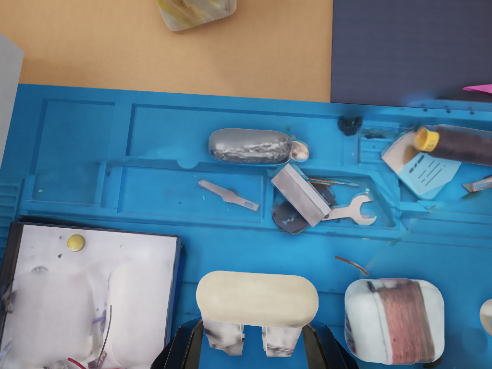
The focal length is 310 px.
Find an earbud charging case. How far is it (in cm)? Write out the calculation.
Position in the image: (382, 306)
Edges: (344, 321), (444, 321)
Span in pixels = 444 − 344 = 100 px
Real span ≈ 5.1 cm
Distance from the camera = focal length × real span / span in pixels = 310 × 5.1 / 100 = 15.8 cm
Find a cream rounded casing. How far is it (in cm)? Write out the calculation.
Position in the image: (219, 297)
Edges: (200, 311), (313, 318)
Span in pixels = √((313 − 200)² + (318 − 311)²) = 113 px
Real span ≈ 5.1 cm
Distance from the camera = focal length × real span / span in pixels = 310 × 5.1 / 113 = 14.0 cm
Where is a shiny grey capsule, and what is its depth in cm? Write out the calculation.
Position in the image: (264, 151)
Edges: (208, 144), (292, 149)
Span in pixels = √((292 − 208)² + (149 − 144)²) = 84 px
Real span ≈ 5.1 cm
Distance from the camera = focal length × real span / span in pixels = 310 × 5.1 / 84 = 18.8 cm
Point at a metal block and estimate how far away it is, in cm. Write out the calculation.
Position in the image: (298, 194)
Edges: (279, 172), (322, 219)
Span in pixels = √((322 − 279)² + (219 − 172)²) = 64 px
Real span ≈ 3.8 cm
Distance from the camera = focal length × real span / span in pixels = 310 × 3.8 / 64 = 18.4 cm
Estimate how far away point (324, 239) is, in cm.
19.1
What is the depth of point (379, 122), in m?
0.200
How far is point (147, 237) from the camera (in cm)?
19.1
